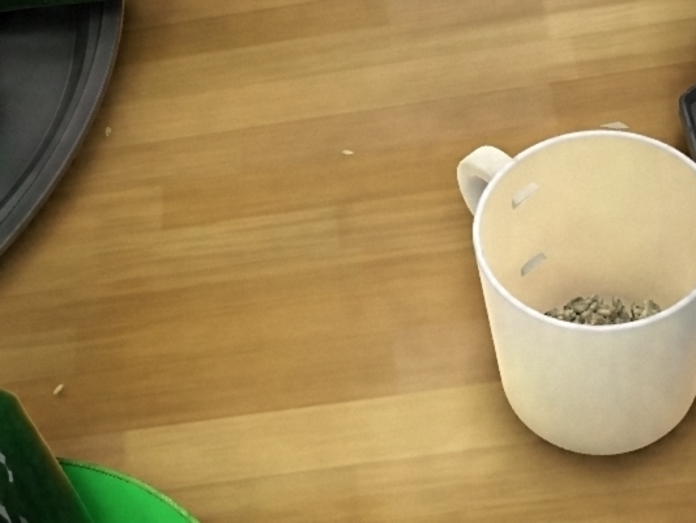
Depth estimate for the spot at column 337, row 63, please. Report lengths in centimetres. 57.7 cm
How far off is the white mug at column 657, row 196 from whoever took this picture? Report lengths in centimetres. 44.0 cm
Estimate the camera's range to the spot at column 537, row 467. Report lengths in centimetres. 46.0 cm
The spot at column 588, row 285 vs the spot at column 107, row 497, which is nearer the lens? the spot at column 107, row 497
